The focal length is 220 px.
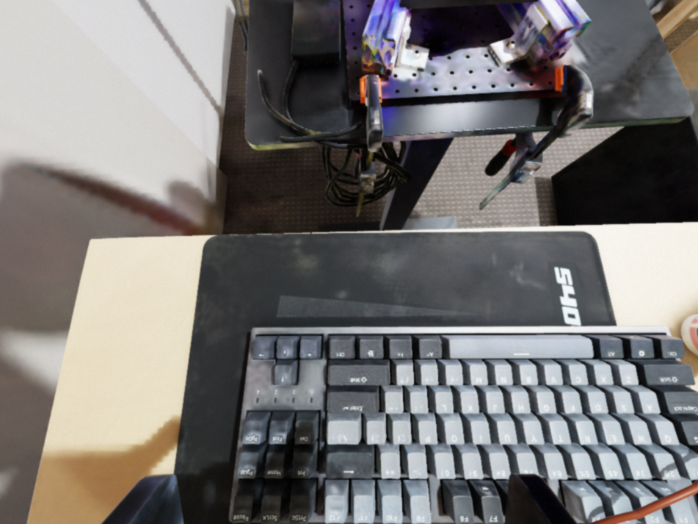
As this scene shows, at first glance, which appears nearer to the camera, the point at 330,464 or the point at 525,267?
the point at 330,464

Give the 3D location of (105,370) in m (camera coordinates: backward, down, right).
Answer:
(-0.215, 0.100, -0.225)

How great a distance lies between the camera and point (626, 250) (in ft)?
0.724

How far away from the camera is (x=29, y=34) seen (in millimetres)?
448

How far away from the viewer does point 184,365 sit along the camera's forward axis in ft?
0.700

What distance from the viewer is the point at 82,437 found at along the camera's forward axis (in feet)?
0.670

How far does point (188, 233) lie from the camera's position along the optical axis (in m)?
0.842

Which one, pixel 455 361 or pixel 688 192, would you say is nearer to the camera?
pixel 455 361

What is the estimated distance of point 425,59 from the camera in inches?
11.66

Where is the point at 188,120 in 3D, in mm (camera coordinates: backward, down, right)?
(-932, -574, -647)

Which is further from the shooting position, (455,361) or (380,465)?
(455,361)

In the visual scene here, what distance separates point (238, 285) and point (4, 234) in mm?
527

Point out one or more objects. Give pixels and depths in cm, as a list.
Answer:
- small black box (321, 22): 31.7 cm

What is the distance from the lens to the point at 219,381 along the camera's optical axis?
20.6 centimetres

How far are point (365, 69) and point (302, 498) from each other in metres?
0.440

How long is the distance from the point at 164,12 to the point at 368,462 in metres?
1.404

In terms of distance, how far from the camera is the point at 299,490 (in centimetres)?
15.7

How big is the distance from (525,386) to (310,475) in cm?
17.5
